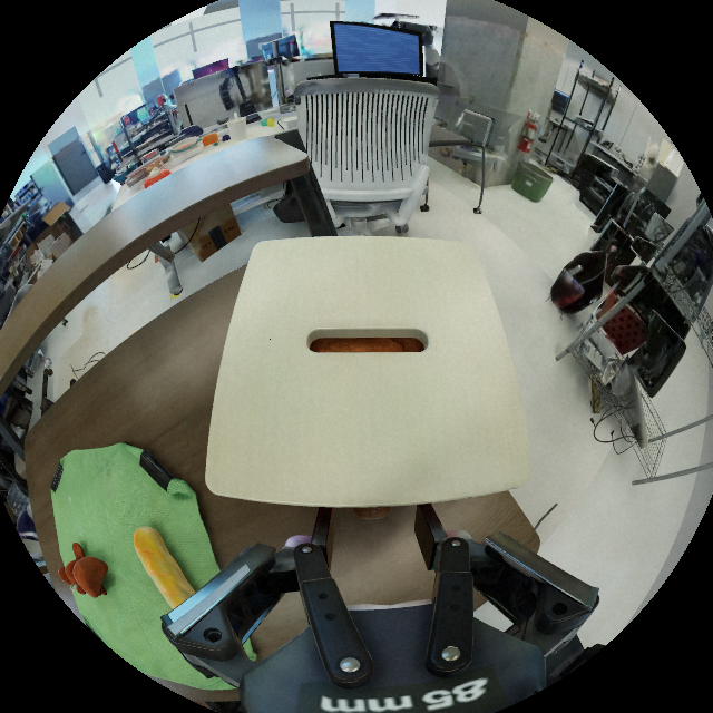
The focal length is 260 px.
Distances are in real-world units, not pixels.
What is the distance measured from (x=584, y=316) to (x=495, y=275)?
659 mm

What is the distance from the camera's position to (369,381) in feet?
0.373

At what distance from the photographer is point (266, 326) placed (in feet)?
0.413

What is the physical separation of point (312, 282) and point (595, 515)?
58.17 inches

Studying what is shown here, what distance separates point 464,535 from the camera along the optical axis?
0.096 m

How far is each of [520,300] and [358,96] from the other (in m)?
1.188

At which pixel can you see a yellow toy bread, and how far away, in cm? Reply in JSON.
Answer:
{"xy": [156, 555], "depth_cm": 13.4}

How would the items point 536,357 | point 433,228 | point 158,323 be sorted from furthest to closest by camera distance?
point 433,228
point 536,357
point 158,323

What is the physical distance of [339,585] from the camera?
0.503 ft

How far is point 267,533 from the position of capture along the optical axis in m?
0.172

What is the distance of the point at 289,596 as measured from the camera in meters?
0.146

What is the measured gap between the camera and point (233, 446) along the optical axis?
0.328 feet

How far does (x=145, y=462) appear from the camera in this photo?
0.180 metres

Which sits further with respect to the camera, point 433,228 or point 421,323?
point 433,228

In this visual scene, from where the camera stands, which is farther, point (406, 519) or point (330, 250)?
point (406, 519)

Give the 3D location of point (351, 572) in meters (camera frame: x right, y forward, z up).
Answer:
(-0.004, 0.159, -0.170)

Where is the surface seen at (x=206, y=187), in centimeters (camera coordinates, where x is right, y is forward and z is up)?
(-13.2, 17.2, 14.9)

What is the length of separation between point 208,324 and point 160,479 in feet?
0.557
